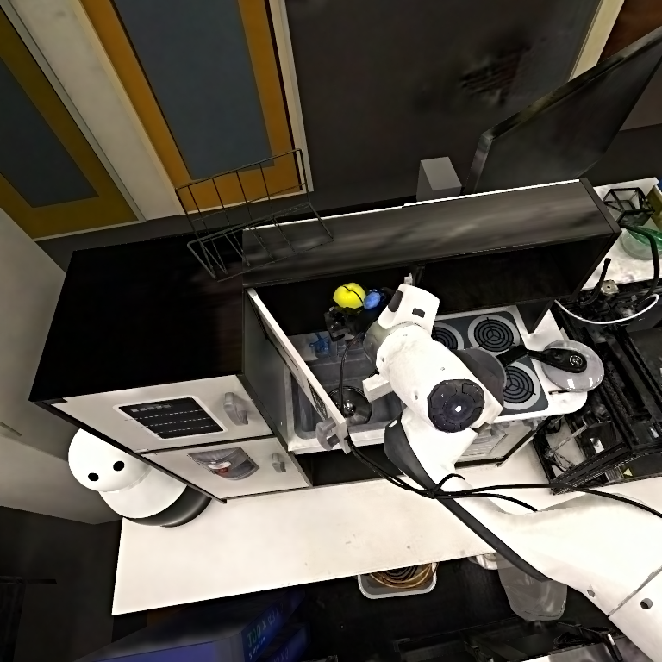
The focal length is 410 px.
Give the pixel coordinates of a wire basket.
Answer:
[303,169]

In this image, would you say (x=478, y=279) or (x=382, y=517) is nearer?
(x=478, y=279)

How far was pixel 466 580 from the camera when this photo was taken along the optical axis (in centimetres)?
190.9

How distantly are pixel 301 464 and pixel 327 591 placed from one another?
1.239 meters

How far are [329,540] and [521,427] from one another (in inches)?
26.16

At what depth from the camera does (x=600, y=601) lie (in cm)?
39.2

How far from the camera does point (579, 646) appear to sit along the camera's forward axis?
910 mm

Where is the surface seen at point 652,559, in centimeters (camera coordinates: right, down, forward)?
(28.4, 20.2, 36.4)

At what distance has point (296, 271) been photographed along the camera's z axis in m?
0.659

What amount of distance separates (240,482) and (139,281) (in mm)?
668

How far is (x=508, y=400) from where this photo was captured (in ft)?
2.946

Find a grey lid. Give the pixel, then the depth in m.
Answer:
(560, 364), 0.907 m

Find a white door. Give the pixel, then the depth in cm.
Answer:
[161, 408], 65.2 cm

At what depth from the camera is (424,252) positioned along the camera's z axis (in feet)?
2.152

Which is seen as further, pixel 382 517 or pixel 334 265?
pixel 382 517

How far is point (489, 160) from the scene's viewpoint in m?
0.790

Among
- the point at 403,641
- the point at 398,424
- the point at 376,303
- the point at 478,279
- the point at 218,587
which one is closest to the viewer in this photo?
the point at 398,424

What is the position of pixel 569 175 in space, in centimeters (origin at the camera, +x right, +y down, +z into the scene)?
(65.6, -42.8, 113.7)

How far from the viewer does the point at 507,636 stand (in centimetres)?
169.0

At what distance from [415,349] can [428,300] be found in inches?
4.07
